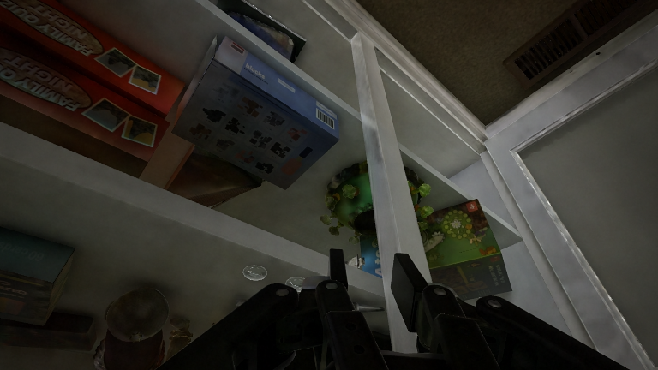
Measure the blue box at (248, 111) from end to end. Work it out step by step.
Physical span ≈ 19.9 cm
Edge pixels: (191, 80), (325, 152)
Span in the image = √((325 - 191)² + (152 - 80)²) = 152 px
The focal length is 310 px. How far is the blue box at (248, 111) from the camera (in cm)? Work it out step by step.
Distance from the camera = focal length × physical span / span in the image = 310 × 19.9 / 152 = 40.6 cm
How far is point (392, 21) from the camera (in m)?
0.757
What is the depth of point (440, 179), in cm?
59.0
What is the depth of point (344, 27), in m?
0.674
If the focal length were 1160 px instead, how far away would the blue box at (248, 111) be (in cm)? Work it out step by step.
Distance from the camera = focal length × physical span / span in the image = 1160 × 19.9 / 152 = 151.9 cm
